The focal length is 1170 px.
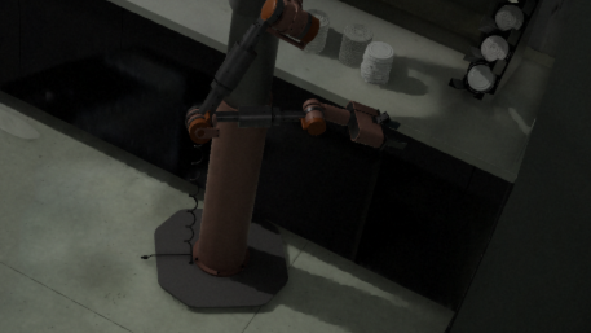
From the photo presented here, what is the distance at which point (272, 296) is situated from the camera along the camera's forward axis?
166.04 inches

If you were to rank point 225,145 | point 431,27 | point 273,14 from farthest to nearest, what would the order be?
point 431,27 → point 225,145 → point 273,14

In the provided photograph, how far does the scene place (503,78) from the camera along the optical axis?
3935mm

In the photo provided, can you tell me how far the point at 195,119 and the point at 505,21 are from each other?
1.28 m

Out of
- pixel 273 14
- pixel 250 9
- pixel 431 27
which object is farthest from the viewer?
pixel 431 27

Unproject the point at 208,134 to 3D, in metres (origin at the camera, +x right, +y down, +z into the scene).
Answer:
(-0.231, -0.086, 3.101)

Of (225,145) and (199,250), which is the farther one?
(199,250)

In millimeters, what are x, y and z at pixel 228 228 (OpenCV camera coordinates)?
(-236, 218, 4088)

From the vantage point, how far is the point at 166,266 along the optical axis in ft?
13.92

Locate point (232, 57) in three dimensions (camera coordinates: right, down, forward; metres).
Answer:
(-0.167, -0.287, 3.077)

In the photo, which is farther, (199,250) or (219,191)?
(199,250)

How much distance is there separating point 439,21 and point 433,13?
1.44 inches

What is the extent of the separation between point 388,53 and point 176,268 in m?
1.12

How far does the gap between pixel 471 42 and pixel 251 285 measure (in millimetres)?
1171

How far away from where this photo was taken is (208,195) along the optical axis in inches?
158.78

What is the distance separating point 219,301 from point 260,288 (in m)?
0.17

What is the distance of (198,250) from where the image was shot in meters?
4.27

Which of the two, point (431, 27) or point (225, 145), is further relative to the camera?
point (431, 27)

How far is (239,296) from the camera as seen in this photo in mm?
4195

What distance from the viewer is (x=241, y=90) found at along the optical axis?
12.012 ft

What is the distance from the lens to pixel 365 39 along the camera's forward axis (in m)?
3.88

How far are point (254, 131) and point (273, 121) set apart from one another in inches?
22.41

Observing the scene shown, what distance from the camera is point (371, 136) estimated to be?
329.4 cm
